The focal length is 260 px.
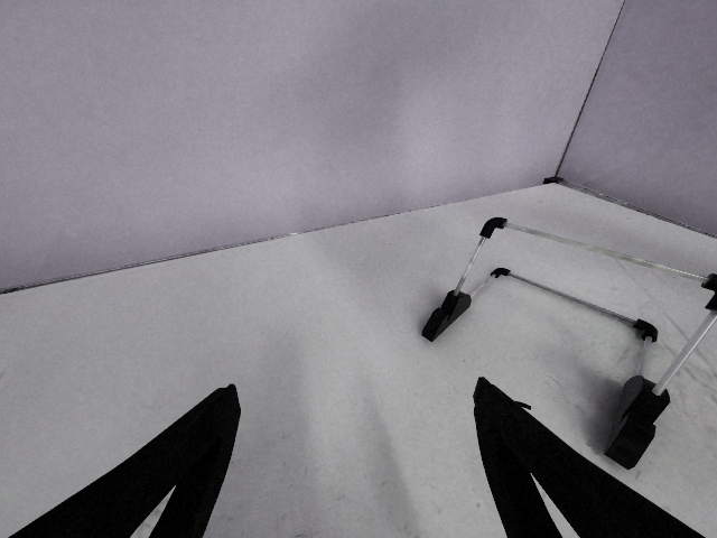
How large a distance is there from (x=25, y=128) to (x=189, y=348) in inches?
14.39

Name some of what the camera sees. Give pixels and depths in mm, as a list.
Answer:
- easel (630, 442): 178 mm

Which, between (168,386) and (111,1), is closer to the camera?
(168,386)

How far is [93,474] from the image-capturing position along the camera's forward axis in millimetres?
198

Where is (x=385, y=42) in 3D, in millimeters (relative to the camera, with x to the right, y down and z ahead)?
(41, -347, 397)

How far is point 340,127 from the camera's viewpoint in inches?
17.53

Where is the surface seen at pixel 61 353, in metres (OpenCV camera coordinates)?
(-0.335, 0.095, 0.291)

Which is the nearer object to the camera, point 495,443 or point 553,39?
point 495,443

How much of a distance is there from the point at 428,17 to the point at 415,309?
0.441 meters

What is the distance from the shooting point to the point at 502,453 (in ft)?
0.268

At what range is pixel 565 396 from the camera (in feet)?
0.746

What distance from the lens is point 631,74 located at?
48.0 cm

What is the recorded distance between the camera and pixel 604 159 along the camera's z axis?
54.9 cm

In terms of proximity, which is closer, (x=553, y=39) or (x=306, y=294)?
(x=306, y=294)

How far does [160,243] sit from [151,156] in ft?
0.496

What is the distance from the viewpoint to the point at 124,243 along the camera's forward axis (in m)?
0.446

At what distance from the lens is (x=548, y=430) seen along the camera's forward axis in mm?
69

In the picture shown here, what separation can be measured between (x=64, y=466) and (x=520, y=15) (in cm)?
79.6
